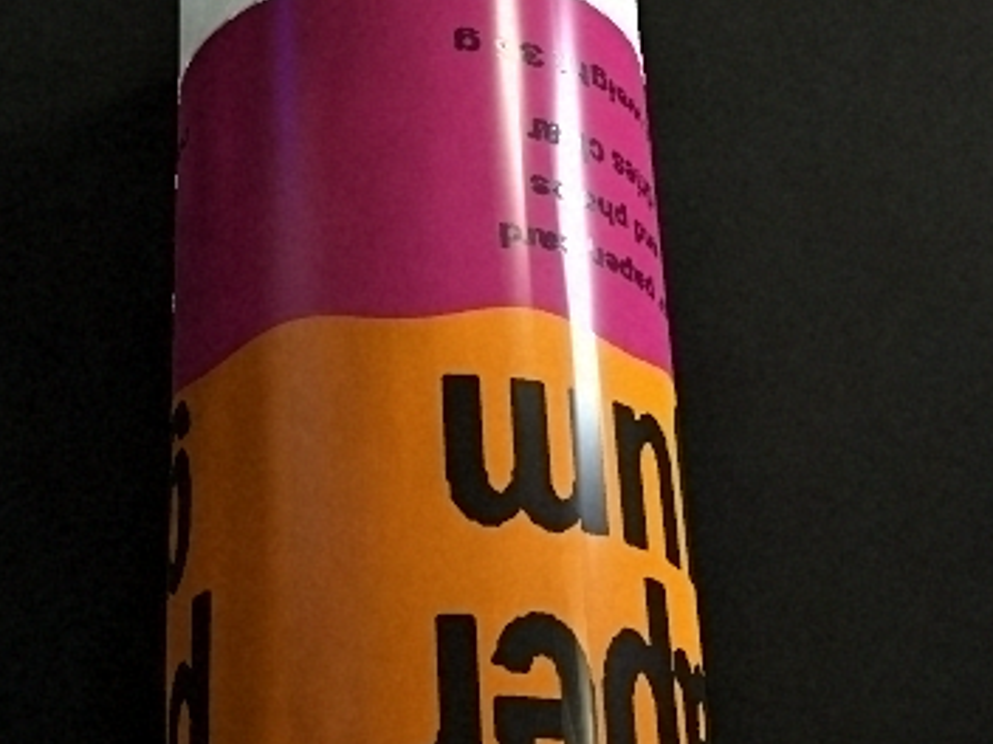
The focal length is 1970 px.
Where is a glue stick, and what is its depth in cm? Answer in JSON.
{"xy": [444, 514], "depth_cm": 10.0}
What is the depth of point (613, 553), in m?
0.101
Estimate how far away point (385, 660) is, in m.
0.097
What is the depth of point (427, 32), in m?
0.113
